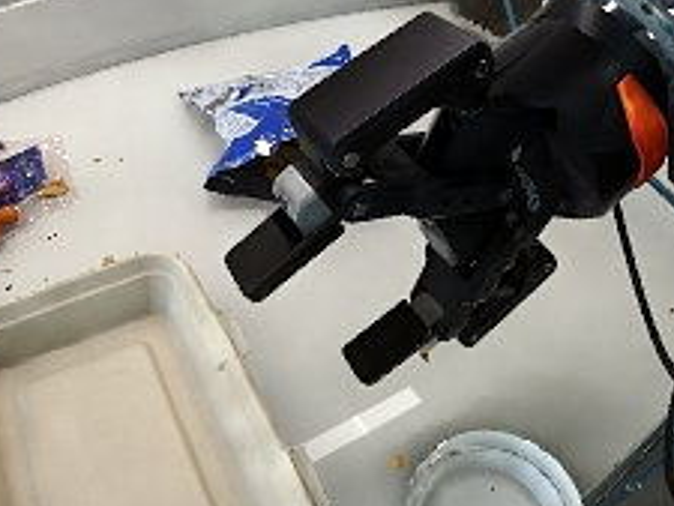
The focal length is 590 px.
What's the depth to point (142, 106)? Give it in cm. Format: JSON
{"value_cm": 53.4}

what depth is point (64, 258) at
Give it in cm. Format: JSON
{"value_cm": 37.0}

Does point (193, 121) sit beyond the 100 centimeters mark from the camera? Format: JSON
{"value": false}

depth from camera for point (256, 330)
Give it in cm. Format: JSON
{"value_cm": 34.0}

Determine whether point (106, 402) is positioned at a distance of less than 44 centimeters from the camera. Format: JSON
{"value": true}

